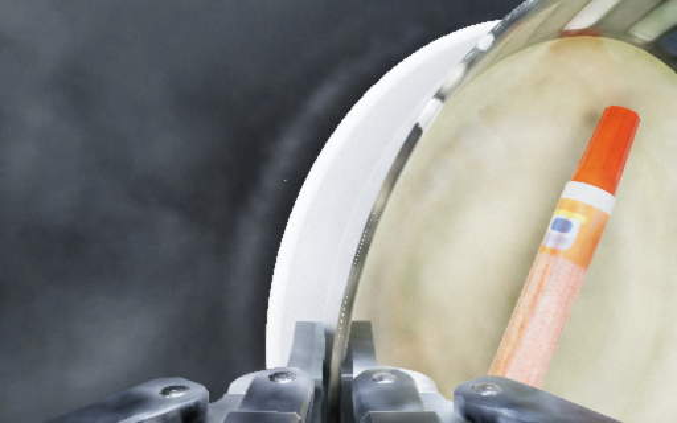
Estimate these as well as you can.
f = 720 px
**Question:** Could you estimate how far the orange marker at (582, 235) is from the camera? Report lengths in cm. Round it.
**Answer:** That's 22 cm.

**Question:** If I drew a straight line from the orange marker at (582, 235) to the spot at pixel (210, 126), how long would it be? Report lengths in cm. Round it.
**Answer:** Roughly 12 cm in a straight line.

**Question:** Please report the distance between the lens and the spot at pixel (318, 192). Report lengths in cm. Round it.
**Answer:** It's 20 cm away.

**Question:** Based on this photo, what's the distance between the spot at pixel (604, 132) and the spot at pixel (115, 78)? Report lengths in cm. Round it.
**Answer:** It's about 15 cm.

**Question:** Give me the depth of the spot at pixel (115, 78). Report lengths in cm. Round it.
**Answer:** Close to 18 cm.

**Question:** Which is further off, the spot at pixel (604, 132) or the spot at pixel (210, 126)?
**Answer:** I'd go with the spot at pixel (604, 132).

